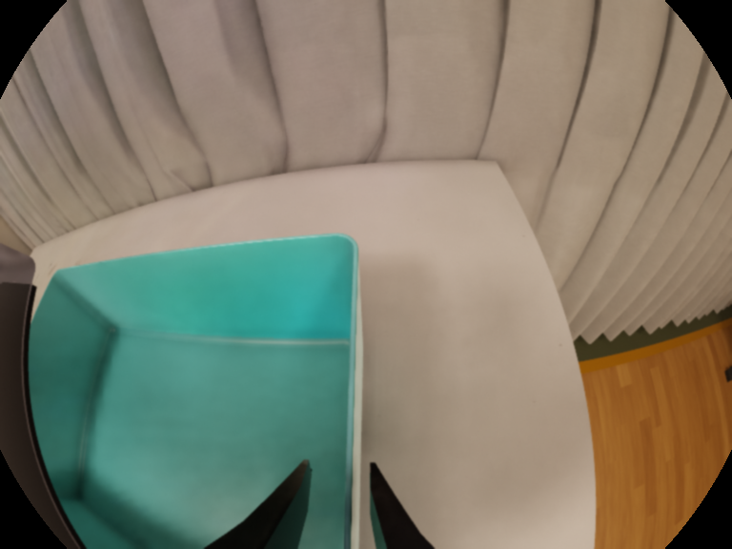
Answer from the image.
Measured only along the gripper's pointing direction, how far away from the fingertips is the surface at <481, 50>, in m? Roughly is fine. approximately 0.19 metres
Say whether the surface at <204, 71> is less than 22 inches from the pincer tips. yes
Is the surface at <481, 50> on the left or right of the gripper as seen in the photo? right
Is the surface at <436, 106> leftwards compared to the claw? no
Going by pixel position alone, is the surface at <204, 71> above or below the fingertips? above
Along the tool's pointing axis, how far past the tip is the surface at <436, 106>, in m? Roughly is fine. approximately 0.24 metres
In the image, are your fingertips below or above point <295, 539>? above
